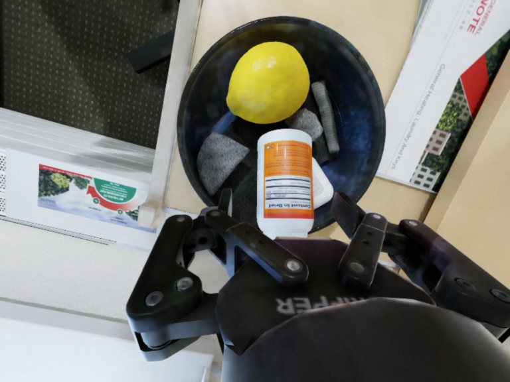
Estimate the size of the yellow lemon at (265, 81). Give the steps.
Real size: about 6.5 cm
Endpoints: (233, 72), (307, 94)
Apparent size = sqrt((307 - 233)^2 + (94 - 72)^2) = 77 px
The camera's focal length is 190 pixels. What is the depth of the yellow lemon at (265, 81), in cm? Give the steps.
Depth = focal length * real size / apparent size = 190 * 6.5 / 77 = 16.0 cm
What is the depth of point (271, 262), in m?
0.075
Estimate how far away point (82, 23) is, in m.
0.778
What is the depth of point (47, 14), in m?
0.768
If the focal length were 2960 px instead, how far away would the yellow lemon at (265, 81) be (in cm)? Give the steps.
Depth = focal length * real size / apparent size = 2960 * 6.5 / 77 = 249.9 cm
